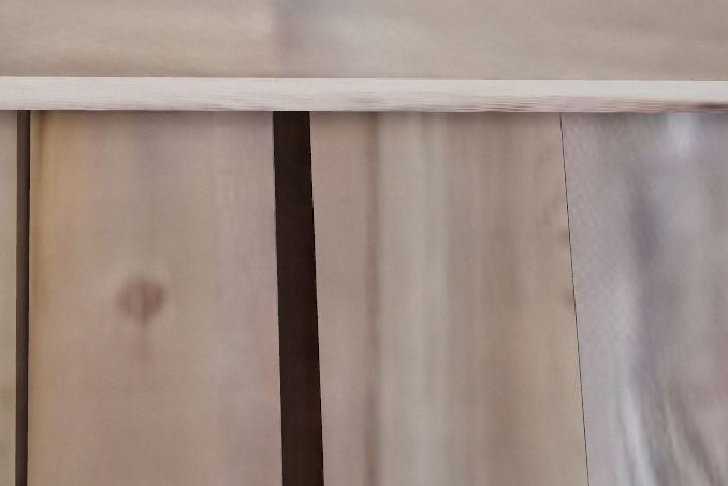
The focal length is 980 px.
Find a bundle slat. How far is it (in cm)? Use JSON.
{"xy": [486, 275], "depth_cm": 21.4}
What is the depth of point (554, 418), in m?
0.21
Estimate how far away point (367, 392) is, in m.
0.21
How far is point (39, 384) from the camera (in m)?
0.21
